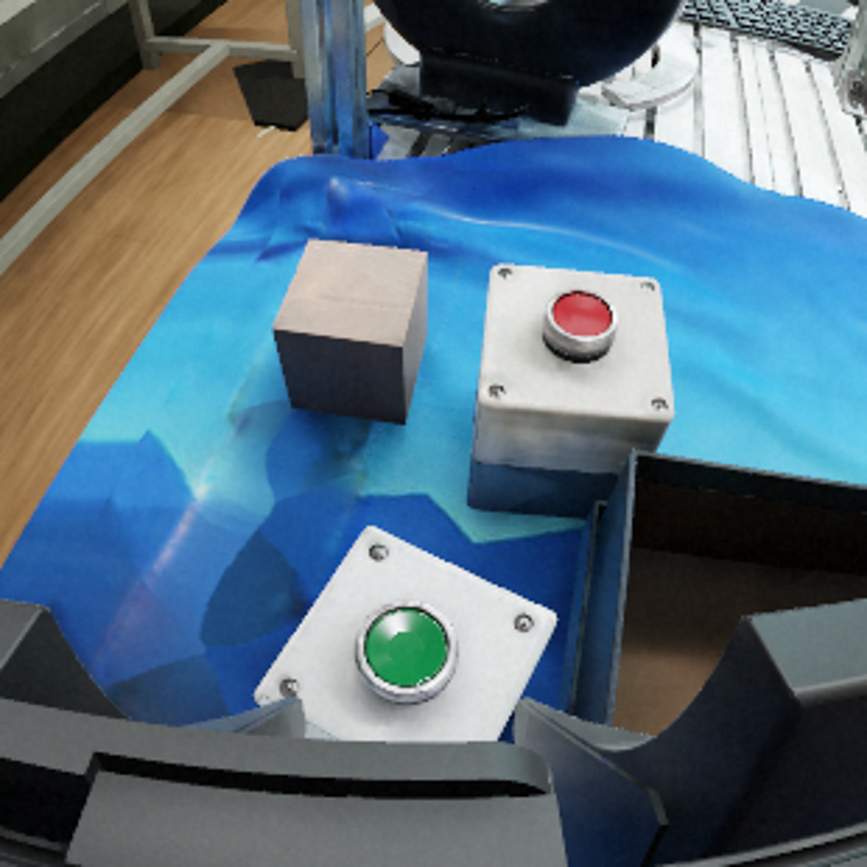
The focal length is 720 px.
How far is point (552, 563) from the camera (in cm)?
29.6
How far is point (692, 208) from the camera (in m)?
0.447
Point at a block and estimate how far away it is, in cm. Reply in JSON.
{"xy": [376, 353], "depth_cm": 30.3}
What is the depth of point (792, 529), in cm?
26.0
